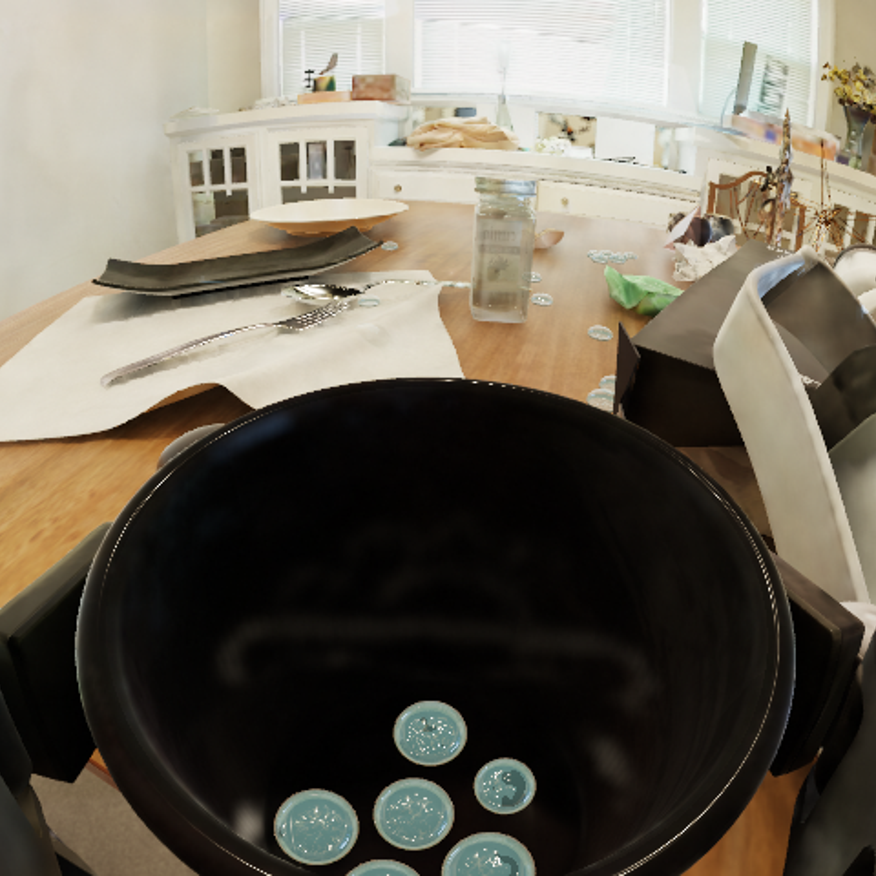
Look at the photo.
[request] Give me the width of the glass jar at column 513, row 265, please. Use metres. A rough figure will do.
[reply] 0.04
[request] Between the black tray and the white plate at column 312, row 216, which is nearer the lens?
[reply] black tray
